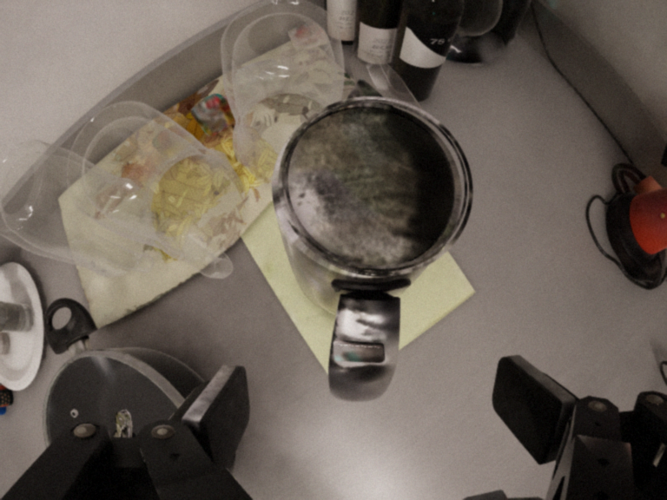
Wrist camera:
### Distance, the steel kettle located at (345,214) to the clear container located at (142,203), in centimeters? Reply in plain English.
The direct distance between the steel kettle located at (345,214) and the clear container located at (142,203) works out to 14.9 cm.

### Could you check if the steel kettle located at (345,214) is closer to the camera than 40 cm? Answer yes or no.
yes

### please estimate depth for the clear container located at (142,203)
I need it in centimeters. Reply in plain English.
The estimated depth of the clear container located at (142,203) from the camera is 21.4 cm.

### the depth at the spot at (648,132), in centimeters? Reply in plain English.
The spot at (648,132) sits 37.5 cm from the camera.

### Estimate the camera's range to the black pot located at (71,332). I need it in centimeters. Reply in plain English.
The depth of the black pot located at (71,332) is 28.9 cm.

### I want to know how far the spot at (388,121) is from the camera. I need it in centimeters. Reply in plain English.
In this image, the depth of the spot at (388,121) is roughly 19.4 cm.

